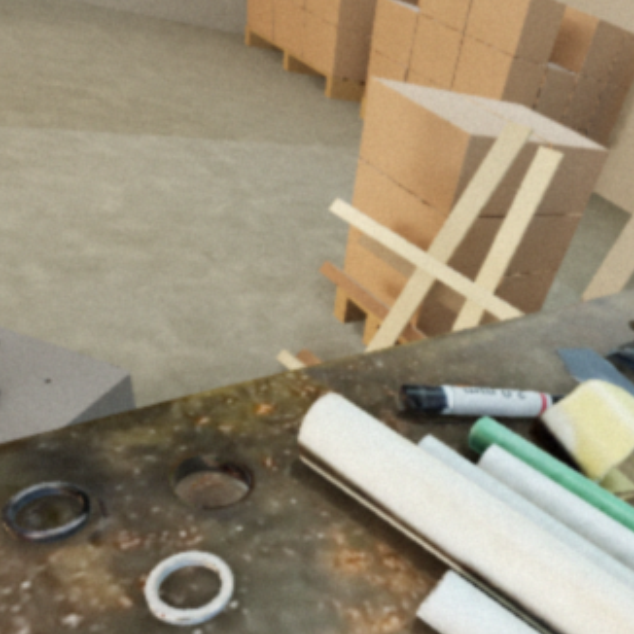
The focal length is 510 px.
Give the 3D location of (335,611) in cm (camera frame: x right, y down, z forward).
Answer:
(0.5, 10.5, 16.9)

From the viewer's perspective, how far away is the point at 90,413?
0.974m

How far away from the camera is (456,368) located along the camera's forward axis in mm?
322

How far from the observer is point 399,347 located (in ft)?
1.096

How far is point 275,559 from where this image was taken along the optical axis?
0.616ft

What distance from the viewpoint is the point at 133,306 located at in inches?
70.24

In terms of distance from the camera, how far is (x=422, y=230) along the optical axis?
4.899 ft

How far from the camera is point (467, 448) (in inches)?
10.07

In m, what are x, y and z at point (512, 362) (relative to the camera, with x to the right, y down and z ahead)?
(0.135, 0.029, 0.339)

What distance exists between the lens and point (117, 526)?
7.78 inches
